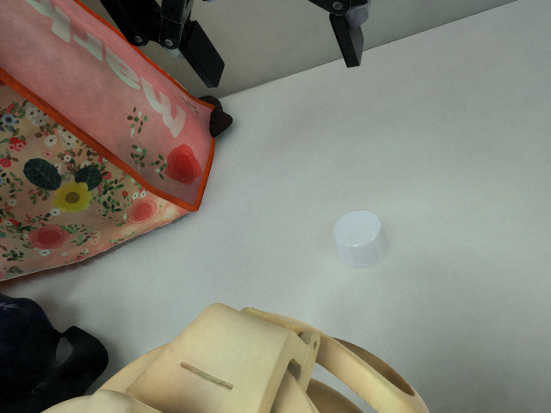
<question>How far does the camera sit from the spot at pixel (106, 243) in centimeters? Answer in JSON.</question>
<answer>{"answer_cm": 51.5}</answer>
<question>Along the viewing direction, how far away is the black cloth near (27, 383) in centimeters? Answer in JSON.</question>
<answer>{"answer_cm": 38.6}</answer>
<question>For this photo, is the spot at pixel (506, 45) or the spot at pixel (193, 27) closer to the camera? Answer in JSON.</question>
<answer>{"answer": "spot at pixel (193, 27)"}</answer>
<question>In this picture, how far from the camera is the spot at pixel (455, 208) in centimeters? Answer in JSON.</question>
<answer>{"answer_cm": 41.5}</answer>
